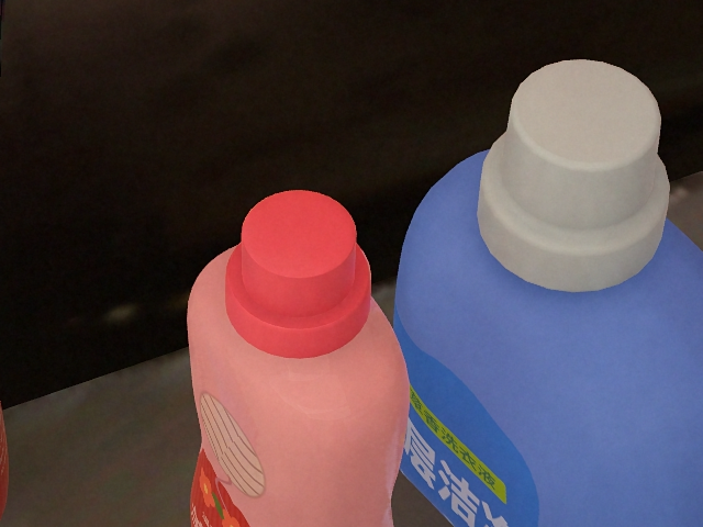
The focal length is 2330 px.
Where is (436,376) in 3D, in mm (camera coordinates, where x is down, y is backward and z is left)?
(32, -667, -24)

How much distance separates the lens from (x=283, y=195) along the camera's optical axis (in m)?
0.569

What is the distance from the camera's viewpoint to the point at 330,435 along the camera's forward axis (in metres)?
0.575

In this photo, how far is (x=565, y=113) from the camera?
2.021 feet

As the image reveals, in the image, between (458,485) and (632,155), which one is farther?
(458,485)

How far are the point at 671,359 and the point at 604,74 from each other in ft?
0.262

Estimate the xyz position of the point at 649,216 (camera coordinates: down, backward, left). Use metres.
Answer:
(-0.013, -0.630, -0.080)

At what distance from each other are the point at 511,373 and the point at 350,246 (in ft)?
0.334

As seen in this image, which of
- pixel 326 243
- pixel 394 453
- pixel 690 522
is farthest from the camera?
pixel 690 522

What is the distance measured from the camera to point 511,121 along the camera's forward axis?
617 millimetres

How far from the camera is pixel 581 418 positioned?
0.636 m

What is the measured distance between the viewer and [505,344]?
2.116ft

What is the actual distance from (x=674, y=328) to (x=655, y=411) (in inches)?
0.92

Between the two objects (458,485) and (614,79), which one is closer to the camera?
(614,79)

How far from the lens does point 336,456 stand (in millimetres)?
580

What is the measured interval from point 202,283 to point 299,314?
1.63 inches

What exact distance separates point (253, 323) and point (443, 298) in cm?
10.4

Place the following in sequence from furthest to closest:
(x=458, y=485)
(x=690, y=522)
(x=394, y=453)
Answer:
(x=458, y=485) > (x=690, y=522) > (x=394, y=453)

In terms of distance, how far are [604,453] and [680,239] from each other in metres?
0.068

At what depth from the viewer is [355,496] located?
59.9cm

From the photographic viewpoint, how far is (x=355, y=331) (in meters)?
0.575

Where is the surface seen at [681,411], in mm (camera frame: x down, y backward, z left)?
(40, -634, -90)
